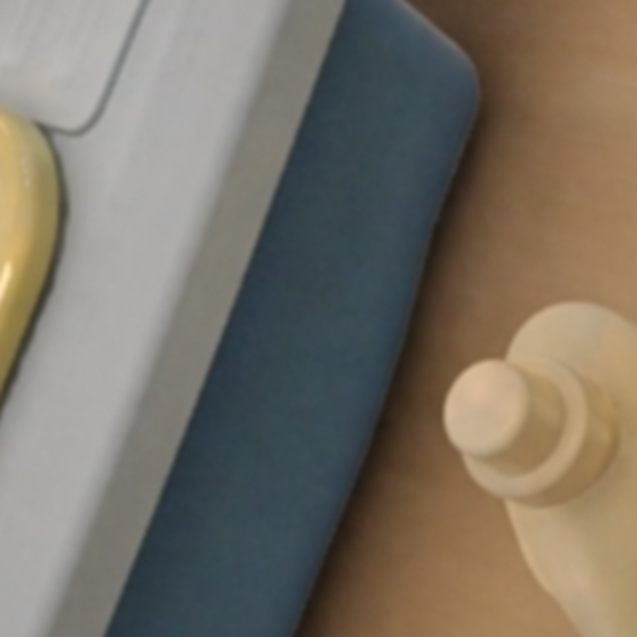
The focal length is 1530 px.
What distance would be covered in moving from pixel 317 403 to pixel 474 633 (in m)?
0.052

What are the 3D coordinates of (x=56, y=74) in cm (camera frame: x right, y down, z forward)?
(-4.3, -4.0, 25.9)

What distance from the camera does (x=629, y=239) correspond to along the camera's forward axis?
281 millimetres

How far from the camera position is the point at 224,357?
27.2 centimetres

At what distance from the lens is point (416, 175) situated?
0.989 ft

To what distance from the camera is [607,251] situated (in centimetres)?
28.4

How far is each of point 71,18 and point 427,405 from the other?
100mm

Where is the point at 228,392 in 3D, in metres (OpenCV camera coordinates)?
(-0.016, 0.013, 0.274)

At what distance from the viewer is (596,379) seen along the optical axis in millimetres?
196

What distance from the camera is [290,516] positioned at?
292 mm

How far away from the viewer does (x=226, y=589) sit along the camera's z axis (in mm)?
285

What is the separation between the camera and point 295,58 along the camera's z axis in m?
0.241

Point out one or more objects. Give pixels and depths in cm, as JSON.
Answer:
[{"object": "yellow dish rack", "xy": [18, 228], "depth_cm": 24.3}]

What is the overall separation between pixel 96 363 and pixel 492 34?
5.04 inches

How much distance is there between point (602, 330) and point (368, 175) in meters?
0.097
